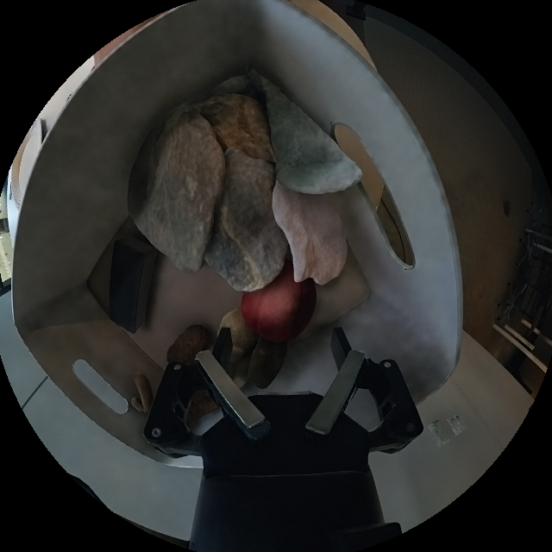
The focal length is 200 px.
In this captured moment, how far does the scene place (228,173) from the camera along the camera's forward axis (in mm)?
112

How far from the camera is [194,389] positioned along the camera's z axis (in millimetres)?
109

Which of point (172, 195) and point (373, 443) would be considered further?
point (172, 195)

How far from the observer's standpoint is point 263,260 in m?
0.143

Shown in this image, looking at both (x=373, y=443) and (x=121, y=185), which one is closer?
(x=373, y=443)

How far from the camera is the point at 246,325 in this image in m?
0.196

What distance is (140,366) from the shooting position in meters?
0.248

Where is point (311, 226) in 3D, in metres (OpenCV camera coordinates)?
(0.024, -0.034, 0.131)

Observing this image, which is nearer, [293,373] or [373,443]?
[373,443]

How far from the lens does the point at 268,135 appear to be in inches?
4.52

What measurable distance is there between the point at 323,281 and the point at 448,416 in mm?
1086

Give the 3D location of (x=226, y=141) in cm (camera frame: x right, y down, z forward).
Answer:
(-3.5, -9.6, 11.5)

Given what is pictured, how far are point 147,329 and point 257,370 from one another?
0.193 m

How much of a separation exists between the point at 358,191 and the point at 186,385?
0.172 metres

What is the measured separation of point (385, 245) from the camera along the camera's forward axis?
0.126 m

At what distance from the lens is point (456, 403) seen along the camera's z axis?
56.9 centimetres

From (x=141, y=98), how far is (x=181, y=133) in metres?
0.040

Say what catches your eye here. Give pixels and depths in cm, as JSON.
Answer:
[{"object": "dark grey rectangular block", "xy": [135, 271], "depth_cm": 19.0}]
